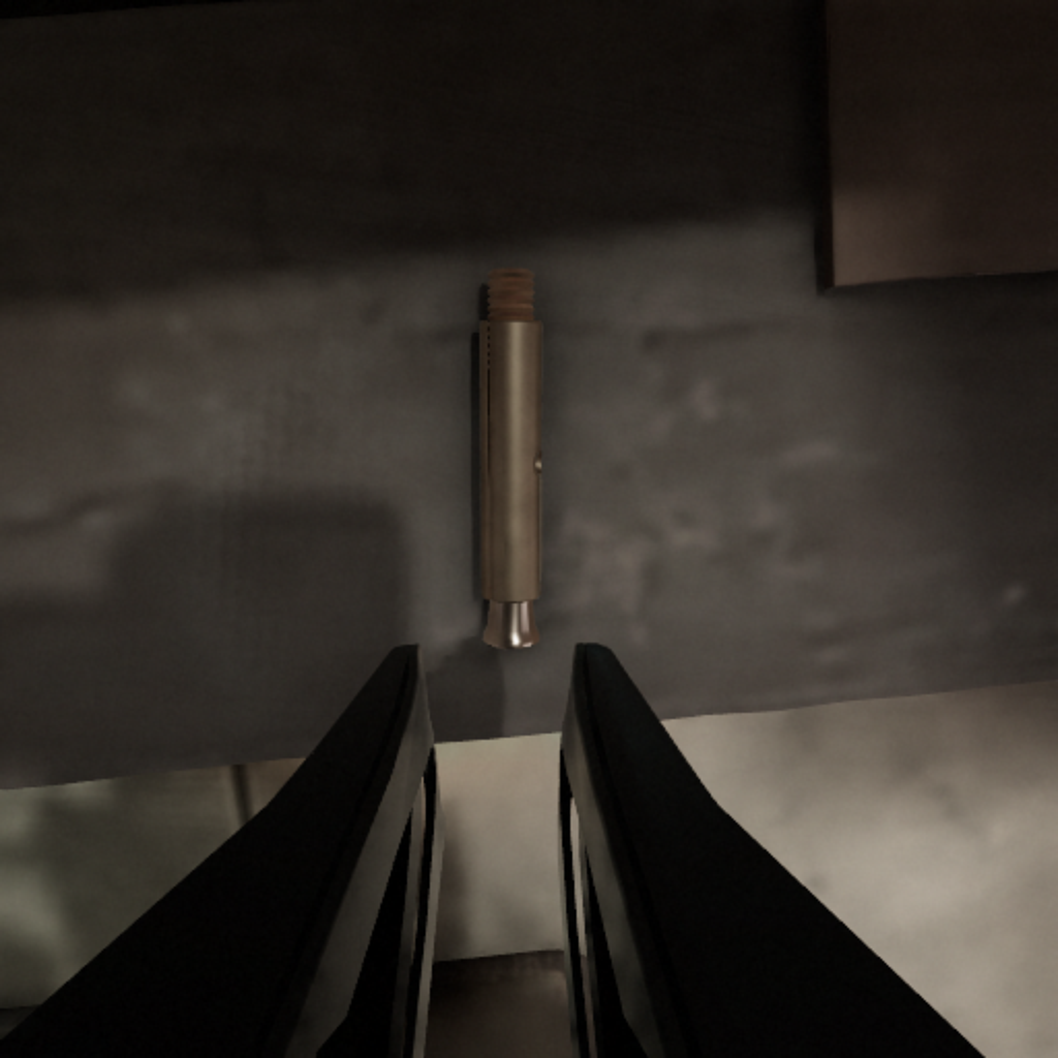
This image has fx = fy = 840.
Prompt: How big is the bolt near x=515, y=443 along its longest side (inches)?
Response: 2.3 inches.

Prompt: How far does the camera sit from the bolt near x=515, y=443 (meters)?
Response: 0.129 meters.

